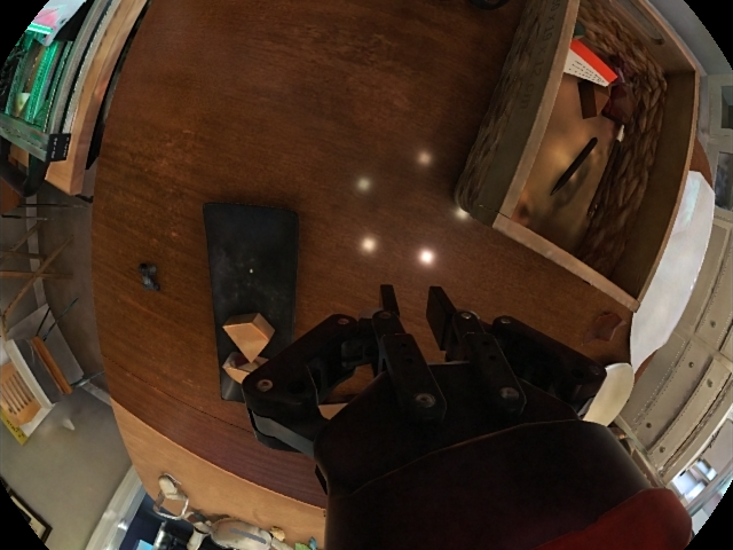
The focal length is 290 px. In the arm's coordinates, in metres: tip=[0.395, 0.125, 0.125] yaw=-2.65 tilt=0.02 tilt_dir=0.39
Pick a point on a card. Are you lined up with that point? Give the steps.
Card: pixel (581, 59)
Going straight down, the gripper lands at: (392, 247)
Offset right in the image ≈ 0.200 m
Offset up in the image ≈ 0.241 m
Image right, in the arm's axes = (cos(yaw), sin(yaw)) = (cos(-2.65), sin(-2.65)) = (-0.882, -0.472)
Image up, in the arm's axes = (-sin(yaw), cos(yaw)) = (0.472, -0.882)
Move = offset right × image right + offset up × image up = 0.200 × (-0.882, -0.472) + 0.241 × (0.472, -0.882) = (-0.063, -0.307) m
New position = tip + move = (0.395, 0.125) + (-0.063, -0.307) = (0.332, -0.182) m
Length of the move = √((-0.063)² + (-0.307)²) = 0.313 m
Lined up (within 0.02 m)? 0.313 ≥ 0.02, so no
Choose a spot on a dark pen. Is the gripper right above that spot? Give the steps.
Dark pen: pixel (589, 148)
Going straight down, the gripper lands at: (392, 247)
Offset right in the image ≈ 0.218 m
Offset up in the image ≈ 0.136 m
Image right, in the arm's axes = (cos(yaw), sin(yaw)) = (cos(-2.65), sin(-2.65)) = (-0.882, -0.472)
Image up, in the arm's axes = (-sin(yaw), cos(yaw)) = (0.472, -0.882)
Move = offset right × image right + offset up × image up = 0.218 × (-0.882, -0.472) + 0.136 × (0.472, -0.882) = (-0.128, -0.223) m
New position = tip + move = (0.395, 0.125) + (-0.128, -0.223) = (0.267, -0.098) m
Length of the move = √((-0.128)² + (-0.223)²) = 0.257 m
Lined up (within 0.02 m)? 0.257 ≥ 0.02, so no
